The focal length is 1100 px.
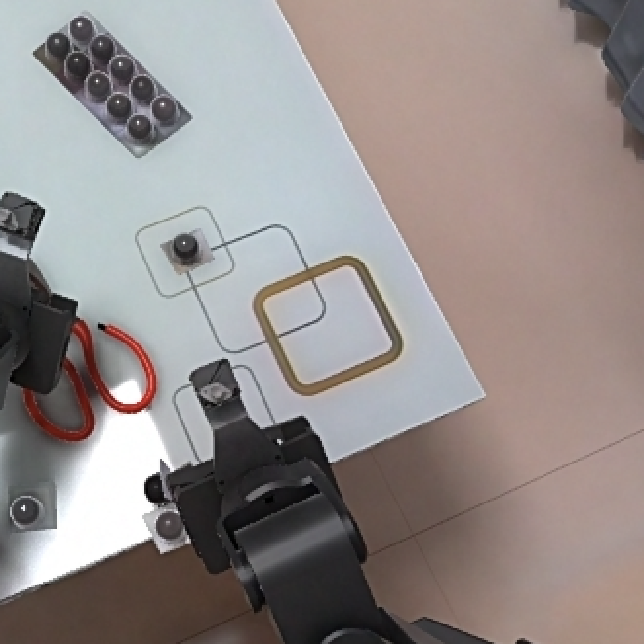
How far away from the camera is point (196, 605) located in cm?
125.2

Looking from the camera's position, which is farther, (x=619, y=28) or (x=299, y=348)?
(x=619, y=28)

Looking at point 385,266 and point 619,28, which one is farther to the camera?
point 619,28

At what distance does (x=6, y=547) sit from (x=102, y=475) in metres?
0.10

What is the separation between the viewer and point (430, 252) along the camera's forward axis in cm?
144.0

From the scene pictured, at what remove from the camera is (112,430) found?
89.3 centimetres

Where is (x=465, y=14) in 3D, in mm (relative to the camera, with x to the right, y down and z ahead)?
(196, -424, 1580)

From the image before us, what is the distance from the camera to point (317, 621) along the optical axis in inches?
24.40

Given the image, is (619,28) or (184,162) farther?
(619,28)

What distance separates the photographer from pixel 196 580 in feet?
4.14

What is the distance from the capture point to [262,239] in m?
0.97

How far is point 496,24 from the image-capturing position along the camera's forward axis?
1576mm

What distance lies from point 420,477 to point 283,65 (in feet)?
1.76

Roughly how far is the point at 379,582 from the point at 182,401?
47.7cm

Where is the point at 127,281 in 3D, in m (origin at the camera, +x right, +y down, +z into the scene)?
(-0.167, -0.034, 0.943)

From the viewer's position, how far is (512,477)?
4.380 ft

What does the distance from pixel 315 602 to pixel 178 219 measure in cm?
44.6

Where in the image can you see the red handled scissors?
[94, 373]
